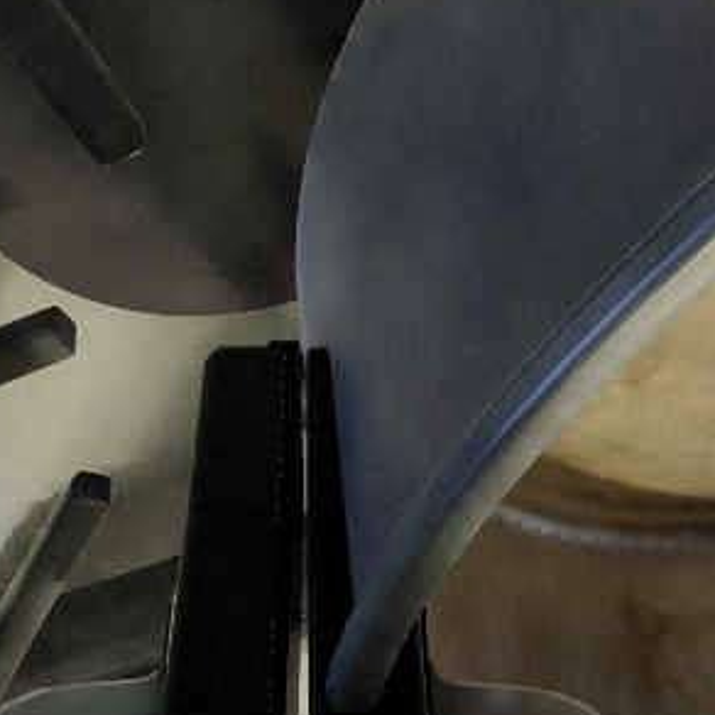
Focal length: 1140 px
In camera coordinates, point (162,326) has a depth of 9 inches.
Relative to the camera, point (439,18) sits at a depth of 3 inches.
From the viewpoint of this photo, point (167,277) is 7 inches away.
